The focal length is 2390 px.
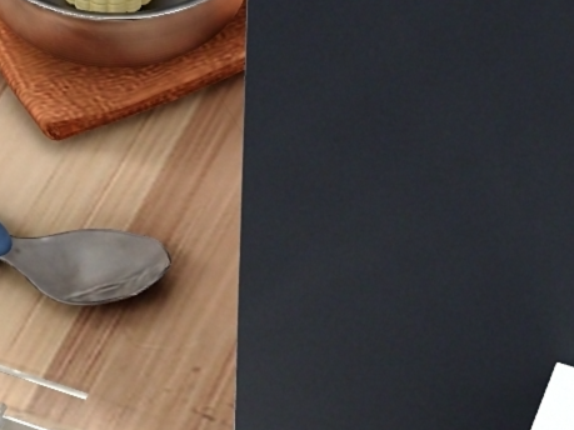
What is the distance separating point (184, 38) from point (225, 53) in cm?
1.6

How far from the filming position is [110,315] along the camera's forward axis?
689mm

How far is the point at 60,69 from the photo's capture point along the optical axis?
2.433ft

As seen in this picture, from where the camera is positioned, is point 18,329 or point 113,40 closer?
point 18,329

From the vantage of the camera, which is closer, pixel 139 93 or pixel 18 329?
pixel 18 329

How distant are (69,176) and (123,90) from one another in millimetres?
33

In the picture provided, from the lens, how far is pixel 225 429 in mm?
664

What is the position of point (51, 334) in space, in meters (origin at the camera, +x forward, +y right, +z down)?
(0.684, -0.067, 0.034)

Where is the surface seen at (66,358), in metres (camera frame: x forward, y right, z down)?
(0.678, -0.063, 0.041)

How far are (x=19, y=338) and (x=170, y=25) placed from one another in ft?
0.369

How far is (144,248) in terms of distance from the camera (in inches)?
27.45

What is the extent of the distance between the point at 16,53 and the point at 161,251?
0.094 meters

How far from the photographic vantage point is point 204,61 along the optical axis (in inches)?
29.34

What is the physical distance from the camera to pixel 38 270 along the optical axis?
695mm

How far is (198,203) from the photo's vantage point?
720 millimetres

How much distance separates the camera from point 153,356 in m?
0.680
